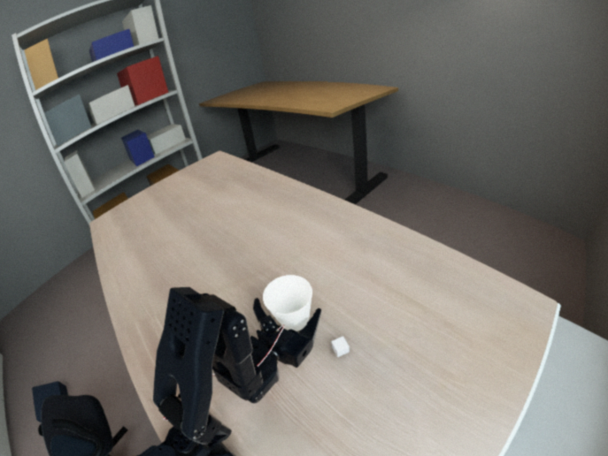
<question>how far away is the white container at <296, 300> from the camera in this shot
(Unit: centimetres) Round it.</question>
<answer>45 cm</answer>
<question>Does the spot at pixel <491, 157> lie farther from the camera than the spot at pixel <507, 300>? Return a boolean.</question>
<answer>True</answer>
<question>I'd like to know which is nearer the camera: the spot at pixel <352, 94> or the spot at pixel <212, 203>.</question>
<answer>The spot at pixel <212, 203></answer>
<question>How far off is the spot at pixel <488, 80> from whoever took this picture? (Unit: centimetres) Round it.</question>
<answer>134 cm</answer>
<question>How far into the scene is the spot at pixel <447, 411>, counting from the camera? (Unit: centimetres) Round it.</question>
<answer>28 cm</answer>
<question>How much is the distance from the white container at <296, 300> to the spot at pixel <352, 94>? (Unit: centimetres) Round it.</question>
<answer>156 cm</answer>
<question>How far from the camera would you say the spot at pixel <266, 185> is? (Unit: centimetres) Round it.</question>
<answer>81 cm</answer>
